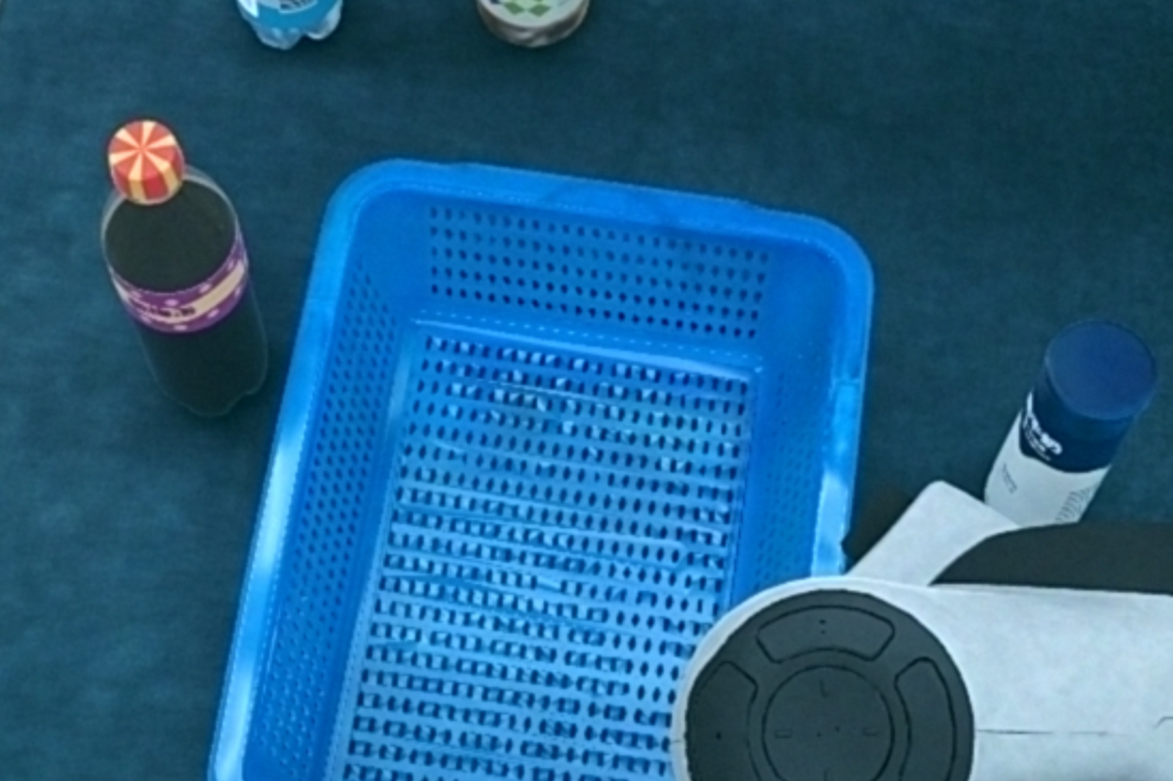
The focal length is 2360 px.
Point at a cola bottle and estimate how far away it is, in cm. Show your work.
Pixel: (187, 270)
Opposite edges: (128, 312), (250, 275)
Size in pixels = sqrt((250 - 128)^2 + (312 - 275)^2) = 127 px
True size: about 6.0 cm
Distance = focal length * true size / size in pixels = 2360 * 6.0 / 127 = 111.5 cm
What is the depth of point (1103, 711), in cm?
56.8
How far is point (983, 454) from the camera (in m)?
1.21
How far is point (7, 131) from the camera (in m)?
1.30
